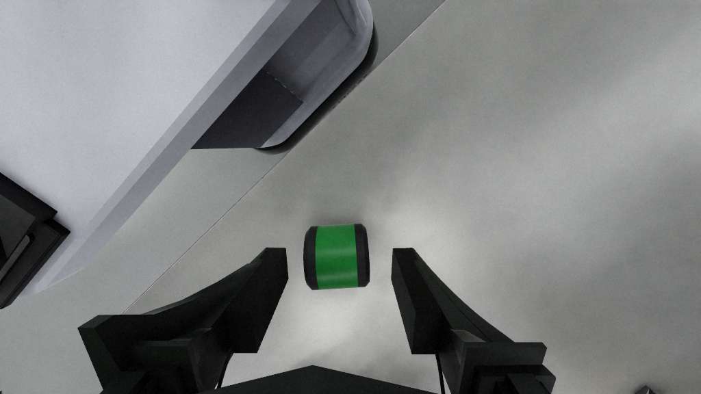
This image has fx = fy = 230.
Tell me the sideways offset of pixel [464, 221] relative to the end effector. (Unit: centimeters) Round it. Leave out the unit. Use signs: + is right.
9
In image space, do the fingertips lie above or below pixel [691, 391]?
Above
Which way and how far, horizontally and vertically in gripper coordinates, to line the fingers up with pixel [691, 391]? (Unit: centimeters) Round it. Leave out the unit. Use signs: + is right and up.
[32, -16]
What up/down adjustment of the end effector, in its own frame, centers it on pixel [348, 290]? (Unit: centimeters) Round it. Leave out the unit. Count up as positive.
-4
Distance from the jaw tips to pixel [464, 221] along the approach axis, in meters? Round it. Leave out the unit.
0.03
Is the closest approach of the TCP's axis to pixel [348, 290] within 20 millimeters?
No
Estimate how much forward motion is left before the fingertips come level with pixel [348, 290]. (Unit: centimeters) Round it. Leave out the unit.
3
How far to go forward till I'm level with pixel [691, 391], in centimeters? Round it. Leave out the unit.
4
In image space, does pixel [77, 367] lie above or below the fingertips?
Below
